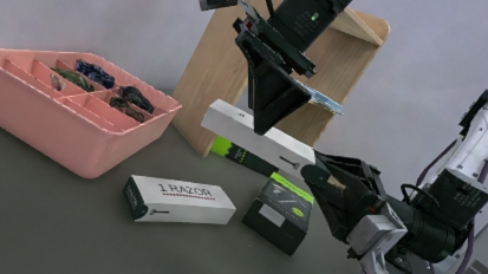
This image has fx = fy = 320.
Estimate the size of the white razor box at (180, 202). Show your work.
True span ≈ 17.5 cm
Opposite edges: (124, 196), (236, 209)
Apparent span = √((236 − 124)² + (209 − 196)²) = 113 px
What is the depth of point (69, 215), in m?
0.373
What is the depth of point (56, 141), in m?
0.434
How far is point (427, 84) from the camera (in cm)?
98.9
